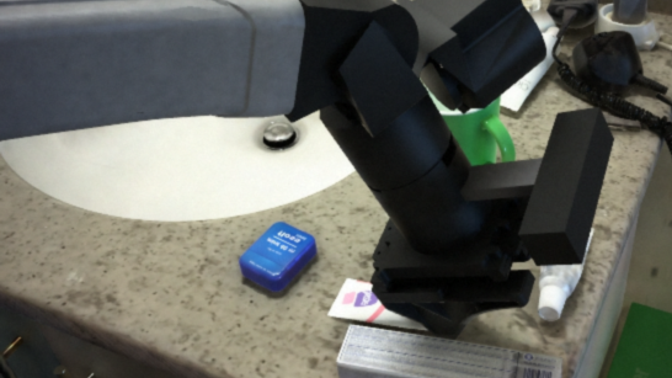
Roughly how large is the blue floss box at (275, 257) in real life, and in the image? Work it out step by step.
Actual span ≈ 5.3 cm
Endpoints: (253, 280), (302, 231)
Apparent span = √((302 - 253)² + (280 - 231)²) = 69 px
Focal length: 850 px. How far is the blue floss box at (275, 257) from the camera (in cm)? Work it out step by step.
Distance = focal length · actual span / apparent span = 850 · 5.3 / 69 = 65.3 cm
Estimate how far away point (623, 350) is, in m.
1.094
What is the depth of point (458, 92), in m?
0.456
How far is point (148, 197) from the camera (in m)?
0.905
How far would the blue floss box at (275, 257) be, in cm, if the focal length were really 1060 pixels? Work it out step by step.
Distance = focal length · actual span / apparent span = 1060 · 5.3 / 69 = 81.4 cm
